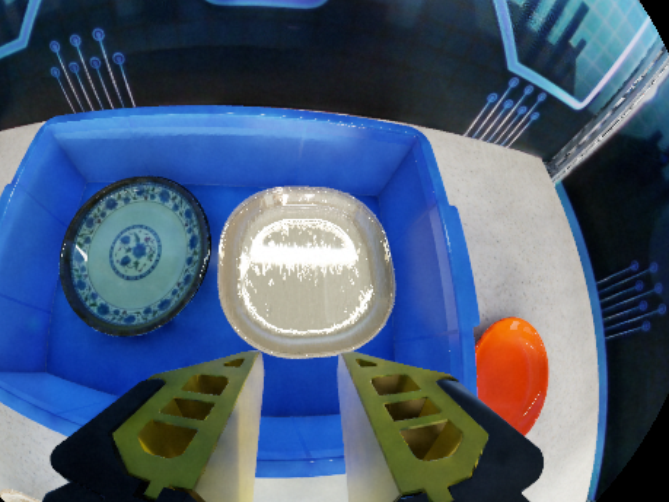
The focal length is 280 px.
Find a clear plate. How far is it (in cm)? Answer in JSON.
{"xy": [295, 272], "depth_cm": 22.9}
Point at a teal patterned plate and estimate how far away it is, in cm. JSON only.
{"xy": [136, 283], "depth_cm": 20.9}
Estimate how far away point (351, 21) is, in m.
0.237
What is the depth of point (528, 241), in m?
0.310
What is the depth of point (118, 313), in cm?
19.3
